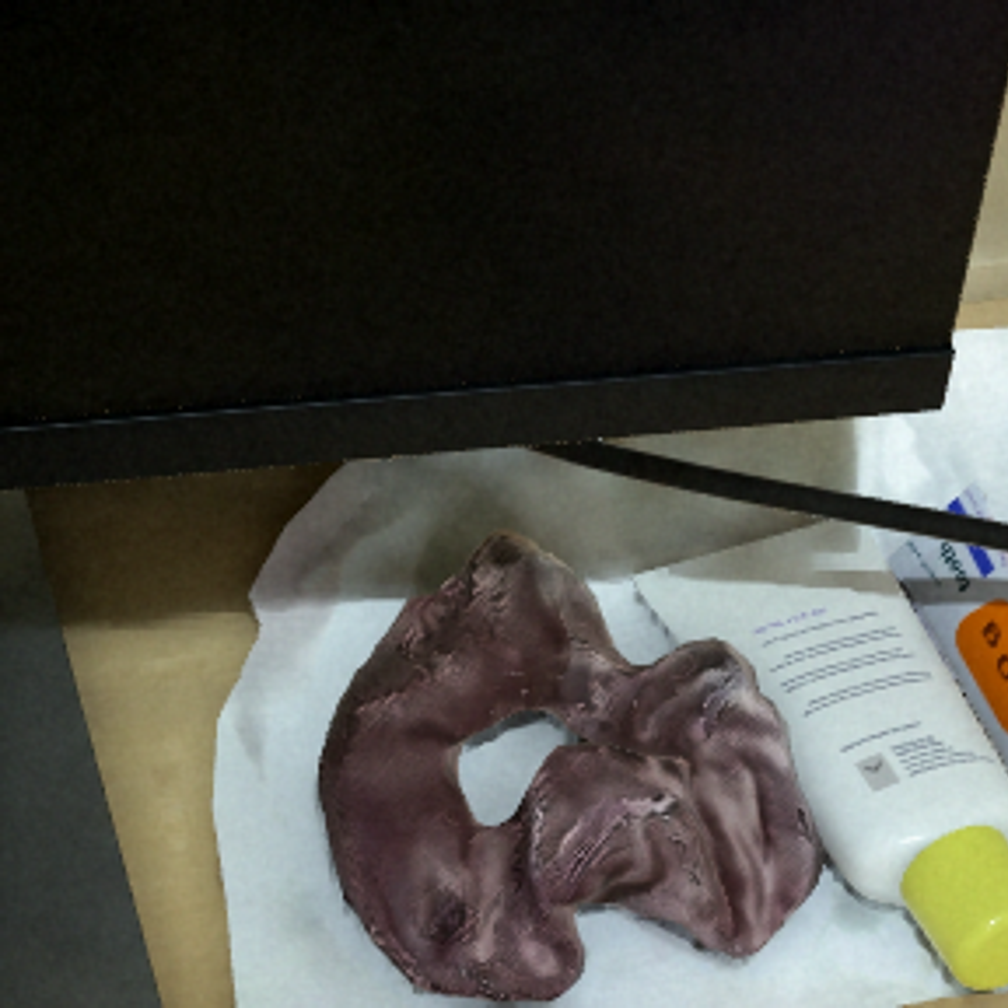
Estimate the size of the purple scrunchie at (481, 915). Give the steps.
Actual size ≈ 9.5 cm
Edge pixels: (322, 810), (776, 708)
Size in the image = √((776 - 322)² + (810 - 708)²) = 465 px
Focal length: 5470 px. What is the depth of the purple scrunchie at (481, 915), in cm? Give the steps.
Distance = focal length × actual size / size in the image = 5470 × 9.5 / 465 = 111.8 cm
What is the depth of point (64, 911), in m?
1.07
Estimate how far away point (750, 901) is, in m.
1.09
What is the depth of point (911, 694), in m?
1.12
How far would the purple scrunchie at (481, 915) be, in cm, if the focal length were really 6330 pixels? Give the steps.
Distance = focal length × actual size / size in the image = 6330 × 9.5 / 465 = 129.3 cm
